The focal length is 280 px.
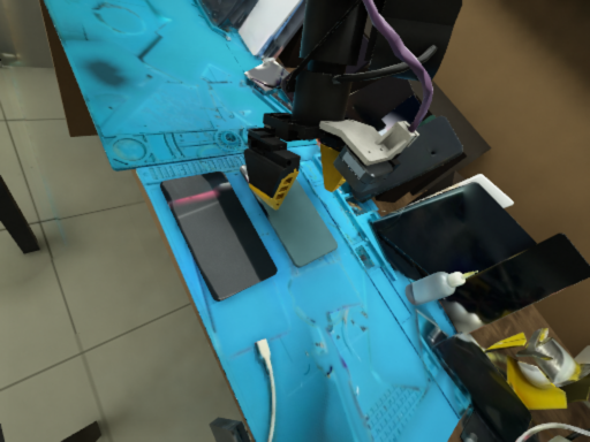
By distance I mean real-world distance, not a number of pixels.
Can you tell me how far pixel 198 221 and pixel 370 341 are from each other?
0.248 meters

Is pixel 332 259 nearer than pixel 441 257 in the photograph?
Yes

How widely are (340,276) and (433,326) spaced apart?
6.22 inches

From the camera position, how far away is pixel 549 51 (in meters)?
0.444

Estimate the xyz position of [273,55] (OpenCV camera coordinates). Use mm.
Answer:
(-40, -309, 527)

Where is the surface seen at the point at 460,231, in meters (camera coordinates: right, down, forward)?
(0.243, 0.016, 0.415)

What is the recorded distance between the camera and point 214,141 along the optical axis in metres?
0.385

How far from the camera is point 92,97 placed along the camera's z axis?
1.097 ft

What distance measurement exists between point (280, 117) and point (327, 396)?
29.2cm

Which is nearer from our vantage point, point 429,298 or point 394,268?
point 429,298

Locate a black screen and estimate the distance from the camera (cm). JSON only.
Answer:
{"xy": [225, 234], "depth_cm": 32.1}

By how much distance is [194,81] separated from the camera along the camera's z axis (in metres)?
0.427

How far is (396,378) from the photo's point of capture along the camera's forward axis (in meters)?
0.334

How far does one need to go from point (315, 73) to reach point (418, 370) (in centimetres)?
36.3

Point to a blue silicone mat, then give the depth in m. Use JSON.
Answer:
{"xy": [197, 283], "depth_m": 0.284}

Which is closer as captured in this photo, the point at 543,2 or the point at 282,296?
the point at 282,296

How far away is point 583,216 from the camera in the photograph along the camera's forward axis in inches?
18.30

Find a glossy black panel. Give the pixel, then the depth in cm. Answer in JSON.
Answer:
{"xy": [538, 283], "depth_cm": 37.4}

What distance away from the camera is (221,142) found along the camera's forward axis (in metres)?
0.388

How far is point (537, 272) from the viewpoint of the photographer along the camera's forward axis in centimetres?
37.6
